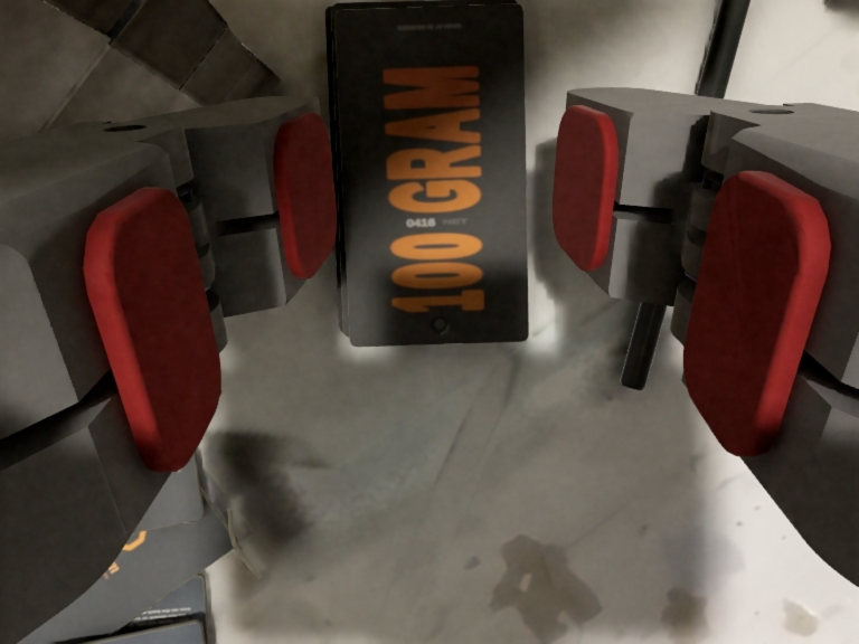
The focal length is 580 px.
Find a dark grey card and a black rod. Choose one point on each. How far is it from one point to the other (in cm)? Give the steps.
Dark grey card: pixel (421, 174), depth ≈ 15.6 cm
Black rod: pixel (713, 65), depth ≈ 17.1 cm
Offset in the image plane ≈ 9.4 cm
Depth offset = 17.1 − 15.6 = 1.5 cm
Straight-line distance = √(offset in the image plane² + depth offset²) = √(9.4² + 1.5²) = 9.5 cm
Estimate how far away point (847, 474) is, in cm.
5.4
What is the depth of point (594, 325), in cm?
18.7
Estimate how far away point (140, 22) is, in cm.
10.8
